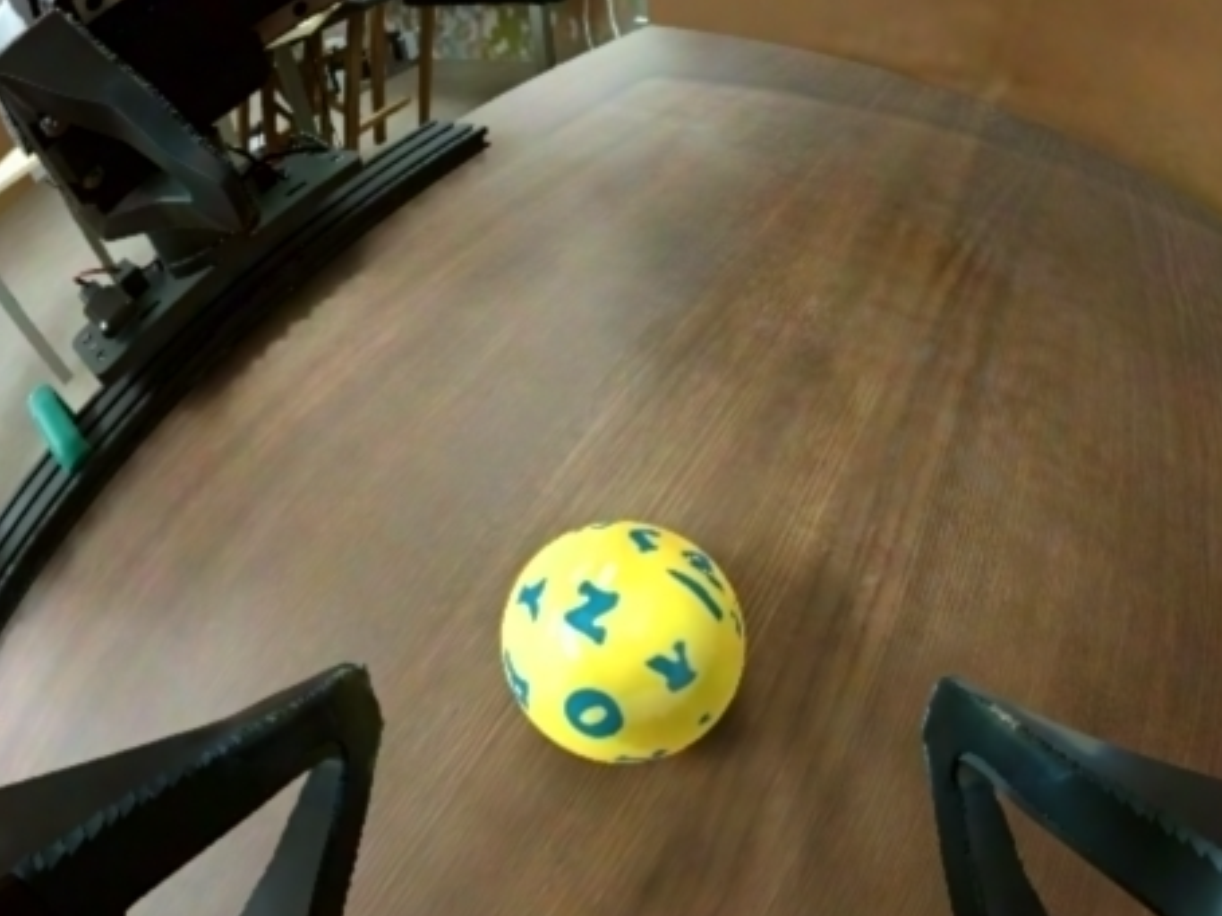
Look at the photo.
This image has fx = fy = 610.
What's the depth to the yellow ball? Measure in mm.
131 mm.

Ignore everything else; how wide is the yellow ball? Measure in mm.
60 mm.

